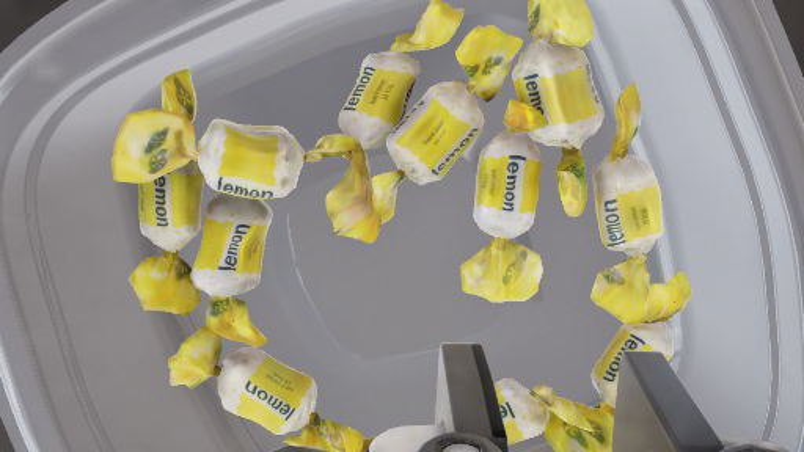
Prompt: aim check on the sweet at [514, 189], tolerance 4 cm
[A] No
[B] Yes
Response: [B]

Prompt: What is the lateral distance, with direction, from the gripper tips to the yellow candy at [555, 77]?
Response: Right: 1.0 cm.

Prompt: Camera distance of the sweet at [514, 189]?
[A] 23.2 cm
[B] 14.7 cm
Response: [A]

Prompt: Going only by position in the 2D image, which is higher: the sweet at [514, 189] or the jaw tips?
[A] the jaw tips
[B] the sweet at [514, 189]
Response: [B]

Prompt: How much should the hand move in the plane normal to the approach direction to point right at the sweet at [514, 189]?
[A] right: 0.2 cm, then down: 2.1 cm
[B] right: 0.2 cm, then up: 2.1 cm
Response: [B]

